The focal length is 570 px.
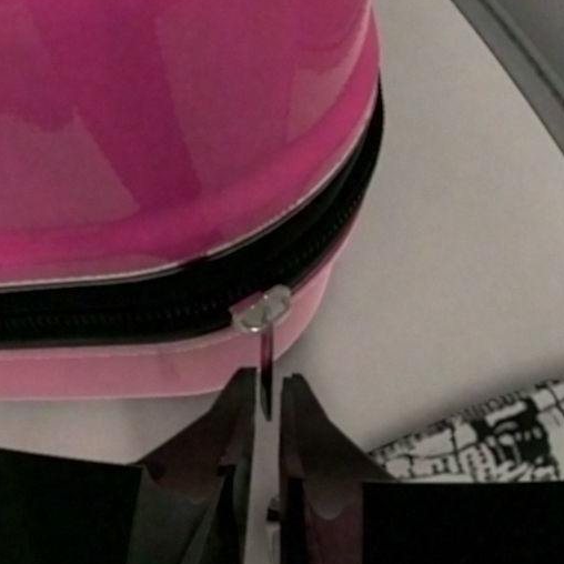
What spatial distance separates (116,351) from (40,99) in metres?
0.086

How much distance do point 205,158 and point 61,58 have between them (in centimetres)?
3.4

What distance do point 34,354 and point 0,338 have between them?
1.8cm

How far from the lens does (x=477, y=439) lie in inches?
8.21

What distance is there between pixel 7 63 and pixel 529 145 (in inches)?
12.11

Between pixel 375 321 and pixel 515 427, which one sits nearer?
pixel 515 427

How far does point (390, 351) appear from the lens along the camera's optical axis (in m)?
0.251

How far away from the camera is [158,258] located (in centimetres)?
10.9

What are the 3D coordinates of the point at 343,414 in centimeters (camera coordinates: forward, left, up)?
(23.8, -2.6, -5.6)

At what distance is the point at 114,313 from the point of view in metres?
0.123

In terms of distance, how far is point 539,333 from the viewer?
256 mm

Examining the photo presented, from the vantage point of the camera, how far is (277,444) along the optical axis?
0.231 meters

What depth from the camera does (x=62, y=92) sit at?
7.3 cm

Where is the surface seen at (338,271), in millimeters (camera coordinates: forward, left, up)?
(268, -26, 5)

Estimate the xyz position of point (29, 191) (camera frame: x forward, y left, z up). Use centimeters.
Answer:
(9.1, 4.3, 1.5)

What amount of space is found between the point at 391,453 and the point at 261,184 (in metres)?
0.138

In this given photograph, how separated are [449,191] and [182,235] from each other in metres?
0.217

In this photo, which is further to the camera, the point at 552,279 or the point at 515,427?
the point at 552,279

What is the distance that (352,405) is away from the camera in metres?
0.239

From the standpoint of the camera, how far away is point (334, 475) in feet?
0.258
